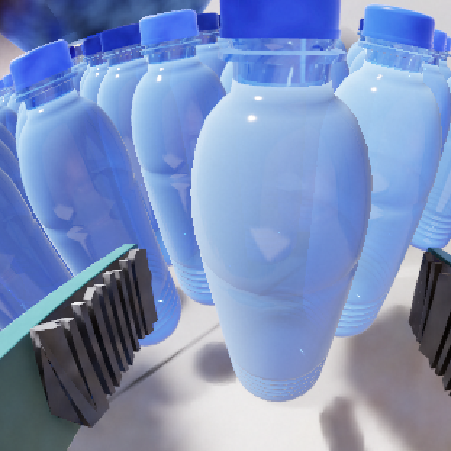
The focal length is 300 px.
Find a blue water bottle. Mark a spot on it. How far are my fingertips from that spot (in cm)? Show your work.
Where the fingertips would meet: at (283, 287), depth ≈ 8.0 cm
Blue water bottle: at (260, 231), depth ≈ 6.9 cm
Forward = object depth - fingertip depth = 6.9 - 8.0 = -1.1 cm
Right of the fingertips ≈ -0.6 cm
Down from the fingertips ≈ -1.4 cm
Straight-line distance = √(forward² + right² + down²) = √((-1.1)² + (-0.6)² + (-1.4)²) = 1.9 cm
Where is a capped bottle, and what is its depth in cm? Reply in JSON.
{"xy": [6, 250], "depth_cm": 9.4}
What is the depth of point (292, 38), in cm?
4.7
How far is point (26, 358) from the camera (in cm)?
3.4
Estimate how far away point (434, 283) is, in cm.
6.5
